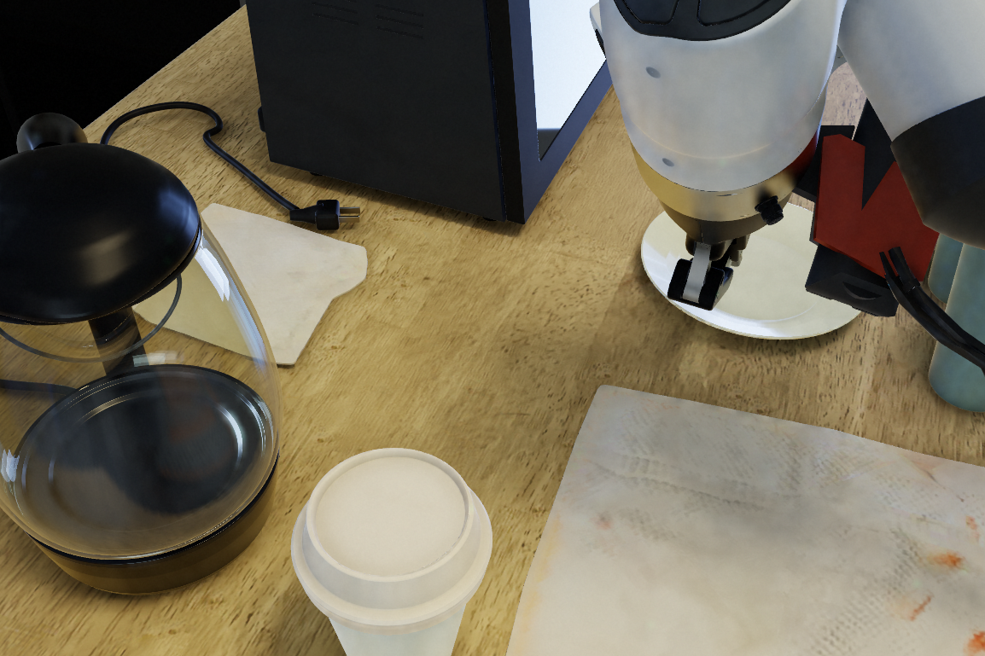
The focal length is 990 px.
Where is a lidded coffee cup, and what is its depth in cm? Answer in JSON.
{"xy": [422, 531], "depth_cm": 43.8}
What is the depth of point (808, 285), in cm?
46.5
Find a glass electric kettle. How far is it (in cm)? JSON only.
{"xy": [114, 259], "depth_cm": 41.3}
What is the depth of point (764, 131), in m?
0.37
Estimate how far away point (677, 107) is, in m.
0.35
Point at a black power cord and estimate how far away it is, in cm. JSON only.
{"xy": [323, 209], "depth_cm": 77.0}
